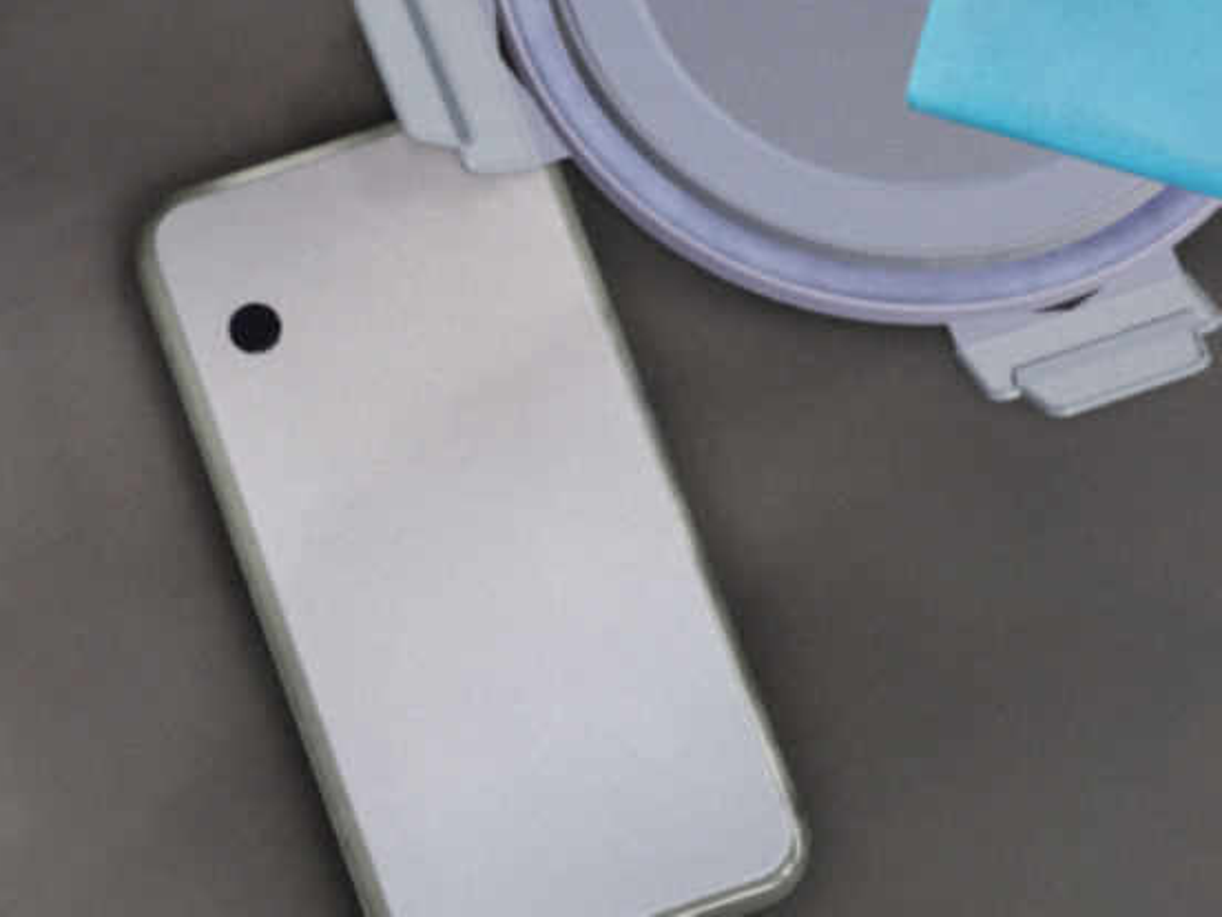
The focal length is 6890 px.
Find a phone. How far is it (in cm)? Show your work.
Position in the image: (543, 712)
Endpoints: (261, 624), (676, 476)
Apparent size = √((676 - 261)² + (624 - 476)²) = 441 px
Real size ≈ 7.4 cm
Distance from the camera = focal length · real size / apparent size = 6890 · 7.4 / 441 = 115.6 cm
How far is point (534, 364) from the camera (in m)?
1.16
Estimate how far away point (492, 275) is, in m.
1.17
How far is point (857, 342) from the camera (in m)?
1.18
